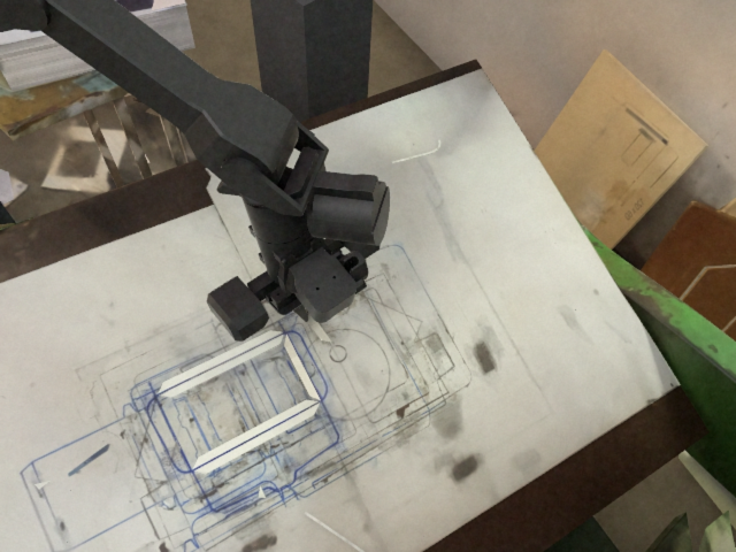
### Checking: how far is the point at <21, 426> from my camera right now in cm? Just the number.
65.2

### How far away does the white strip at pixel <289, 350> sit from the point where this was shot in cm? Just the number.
73.4

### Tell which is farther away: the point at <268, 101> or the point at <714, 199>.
point at <714, 199>

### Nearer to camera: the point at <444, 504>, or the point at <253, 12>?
point at <444, 504>

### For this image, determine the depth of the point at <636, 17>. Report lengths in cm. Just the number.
142.4

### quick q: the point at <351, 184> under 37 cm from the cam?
no

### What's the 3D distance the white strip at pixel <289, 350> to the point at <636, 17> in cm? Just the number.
120.6

